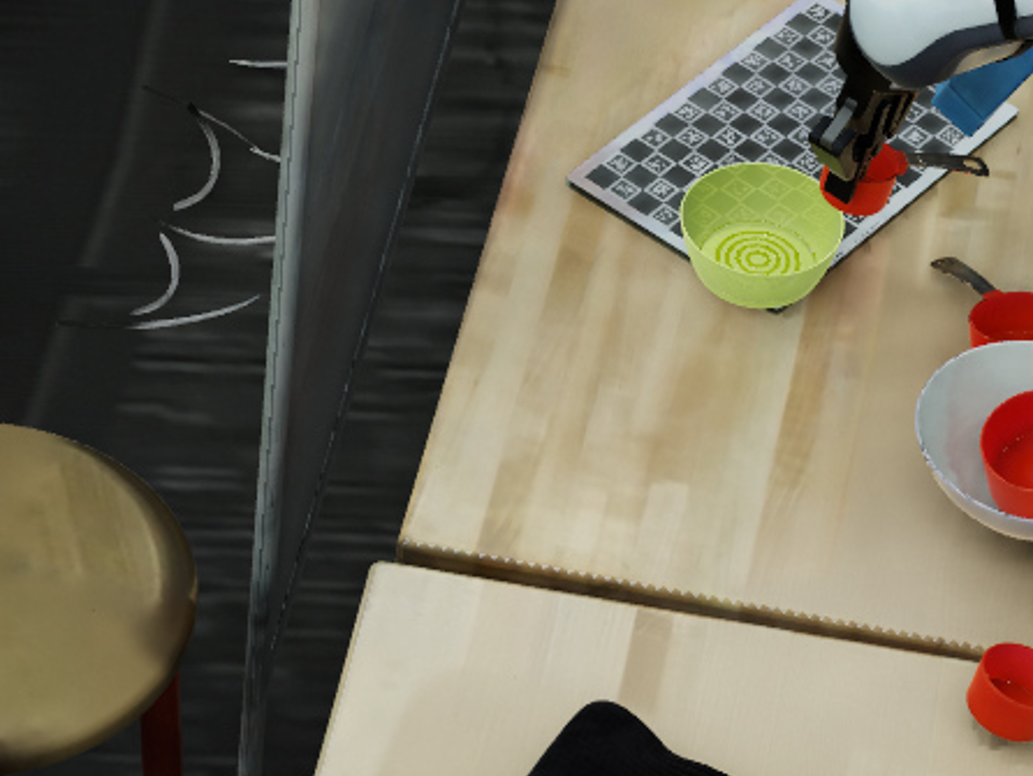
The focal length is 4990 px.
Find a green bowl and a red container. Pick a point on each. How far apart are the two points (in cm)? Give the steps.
Green bowl: pixel (770, 255), depth ≈ 361.7 cm
Red container: pixel (895, 165), depth ≈ 355.7 cm
Gap across the image ≈ 11.1 cm
Depth gap = 361.7 - 355.7 = 6.0 cm
Total distance = √(gap across the image² + depth gap²) = √(11.1² + 6.0²) = 12.6 cm
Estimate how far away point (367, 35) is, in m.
3.962
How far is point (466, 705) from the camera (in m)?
3.297
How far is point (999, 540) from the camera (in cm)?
346.1
